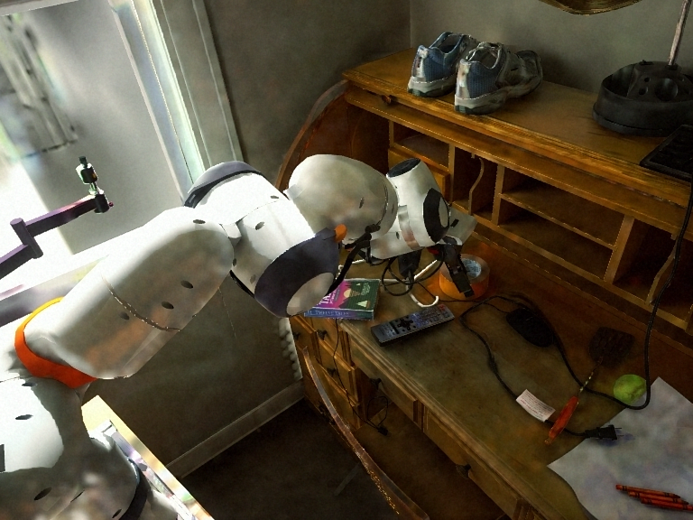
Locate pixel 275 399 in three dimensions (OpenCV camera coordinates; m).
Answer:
(-0.257, 0.506, 1.772)

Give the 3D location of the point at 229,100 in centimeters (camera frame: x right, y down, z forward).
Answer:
(-27.5, -37.5, 114.9)

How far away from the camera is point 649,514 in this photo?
2.483 feet

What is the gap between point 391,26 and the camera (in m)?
1.33

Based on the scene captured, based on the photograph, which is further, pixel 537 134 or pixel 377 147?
pixel 377 147

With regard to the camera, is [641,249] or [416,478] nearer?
[641,249]

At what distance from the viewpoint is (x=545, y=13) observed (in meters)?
1.04

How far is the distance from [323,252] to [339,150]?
0.84 meters

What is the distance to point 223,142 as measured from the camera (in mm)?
1175

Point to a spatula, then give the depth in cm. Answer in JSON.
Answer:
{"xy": [567, 412], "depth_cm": 88.2}

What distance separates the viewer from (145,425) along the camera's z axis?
1.46 m

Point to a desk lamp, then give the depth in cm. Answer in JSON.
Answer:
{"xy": [636, 101], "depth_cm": 80.1}

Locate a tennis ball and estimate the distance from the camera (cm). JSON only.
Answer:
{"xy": [630, 393], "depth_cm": 86.8}

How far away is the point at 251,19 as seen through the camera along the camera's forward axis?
109.2cm

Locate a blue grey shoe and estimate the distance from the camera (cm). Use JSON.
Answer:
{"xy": [492, 86], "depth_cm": 92.5}

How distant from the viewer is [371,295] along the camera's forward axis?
1149mm

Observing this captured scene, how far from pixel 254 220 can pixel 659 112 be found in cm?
68.7

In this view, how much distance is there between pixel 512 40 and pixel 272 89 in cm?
57.8

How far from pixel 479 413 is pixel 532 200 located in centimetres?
44.6

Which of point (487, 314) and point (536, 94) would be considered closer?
point (536, 94)

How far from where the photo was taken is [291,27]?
1158mm
